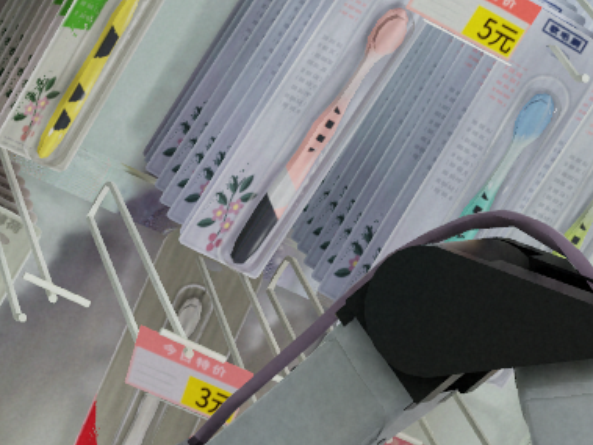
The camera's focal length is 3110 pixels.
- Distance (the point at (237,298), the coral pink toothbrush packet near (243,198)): 20 centimetres
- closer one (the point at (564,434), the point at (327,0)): The point at (564,434)
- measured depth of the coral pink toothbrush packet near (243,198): 186 centimetres
